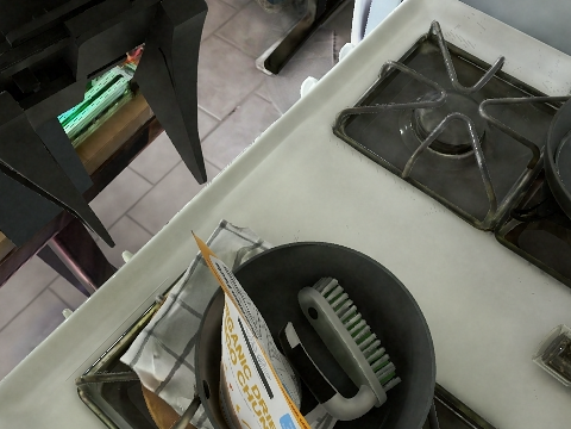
1. If you measured from the camera, how much farther would the grate at pixel (485, 175) be than the mango pack at pixel (271, 399)? Measure in centimetres. Round it.
28 cm
2. For this image, determine the depth of the brush at pixel (330, 312). Measure in centimetres. Round it.
41 cm
3. camera to point (41, 235) distance pls
Measure in centimetres. Round it.
81 cm
